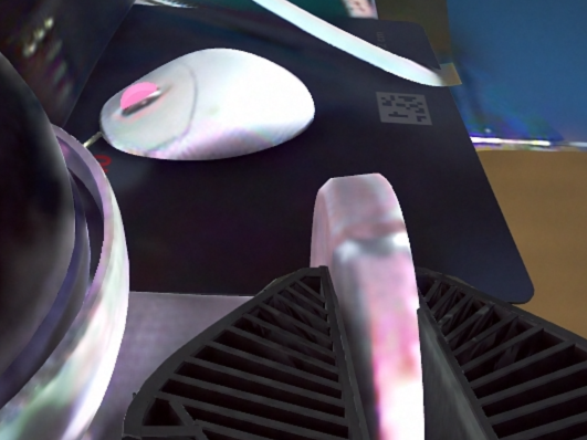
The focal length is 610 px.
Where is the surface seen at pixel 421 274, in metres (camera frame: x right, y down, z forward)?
(0.020, 0.009, 0.096)

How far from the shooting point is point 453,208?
290mm

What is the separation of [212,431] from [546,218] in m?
1.422

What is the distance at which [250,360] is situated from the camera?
0.073m

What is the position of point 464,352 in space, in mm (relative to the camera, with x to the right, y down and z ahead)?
(21, 16, 75)

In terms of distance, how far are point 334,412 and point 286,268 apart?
0.624 ft

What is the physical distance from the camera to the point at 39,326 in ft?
0.280

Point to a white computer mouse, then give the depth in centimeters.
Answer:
[152, 122], 28.1 centimeters

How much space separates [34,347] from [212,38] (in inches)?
12.51

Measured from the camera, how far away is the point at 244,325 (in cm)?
8.2

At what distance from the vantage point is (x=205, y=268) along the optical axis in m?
0.251

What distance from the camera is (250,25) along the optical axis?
1.271 ft

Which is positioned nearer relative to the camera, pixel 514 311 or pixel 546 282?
pixel 514 311

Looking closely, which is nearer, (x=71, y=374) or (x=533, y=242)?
(x=71, y=374)

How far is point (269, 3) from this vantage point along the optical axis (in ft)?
1.090

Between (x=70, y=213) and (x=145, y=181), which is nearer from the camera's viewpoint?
(x=70, y=213)

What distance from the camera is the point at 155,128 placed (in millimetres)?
281

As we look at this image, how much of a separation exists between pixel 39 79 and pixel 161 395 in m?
0.236
